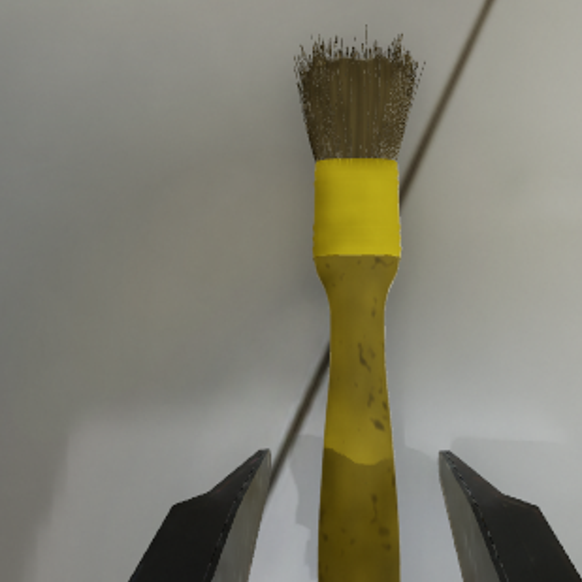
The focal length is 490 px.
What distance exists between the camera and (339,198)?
0.485 ft

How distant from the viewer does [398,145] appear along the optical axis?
152 mm

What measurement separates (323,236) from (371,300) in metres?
0.024

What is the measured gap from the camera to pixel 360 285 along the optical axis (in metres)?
0.140

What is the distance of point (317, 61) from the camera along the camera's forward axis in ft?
0.516

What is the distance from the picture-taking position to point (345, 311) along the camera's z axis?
5.48 inches

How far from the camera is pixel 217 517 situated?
0.303ft

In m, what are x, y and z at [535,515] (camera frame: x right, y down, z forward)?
(0.045, 0.040, 0.085)

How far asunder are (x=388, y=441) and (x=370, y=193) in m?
0.072

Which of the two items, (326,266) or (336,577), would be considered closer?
(336,577)

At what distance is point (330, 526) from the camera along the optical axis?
125mm

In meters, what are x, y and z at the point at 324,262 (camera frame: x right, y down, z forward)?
(0.011, -0.009, 0.144)

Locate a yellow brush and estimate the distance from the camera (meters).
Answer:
(364,535), 0.123 meters

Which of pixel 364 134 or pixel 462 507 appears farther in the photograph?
pixel 364 134

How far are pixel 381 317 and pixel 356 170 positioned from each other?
4.7 cm

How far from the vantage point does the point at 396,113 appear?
0.152 meters

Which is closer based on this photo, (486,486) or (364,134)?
(486,486)
